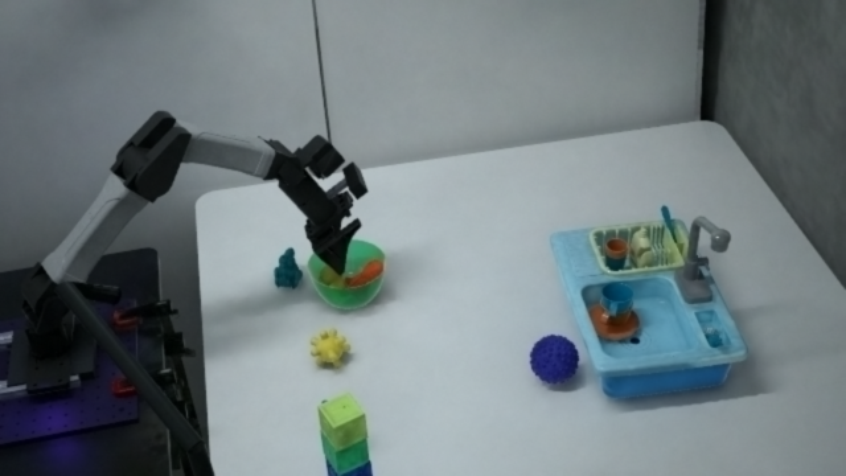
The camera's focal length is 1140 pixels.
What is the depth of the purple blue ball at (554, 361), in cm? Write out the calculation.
True size ≈ 8.4 cm
Edge pixels: (554, 334), (554, 383)
Apparent size = 383 - 334 = 49 px
Depth = focal length × true size / apparent size = 1140 × 8.4 / 49 = 195.4 cm
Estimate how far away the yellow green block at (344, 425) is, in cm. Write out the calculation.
True size ≈ 7.4 cm
Edge pixels: (332, 399), (353, 444)
Apparent size = √((353 - 332)² + (444 - 399)²) = 50 px
Depth = focal length × true size / apparent size = 1140 × 7.4 / 50 = 168.7 cm
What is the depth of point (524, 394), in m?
2.010
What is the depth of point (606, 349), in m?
2.032
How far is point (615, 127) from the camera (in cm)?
266.1
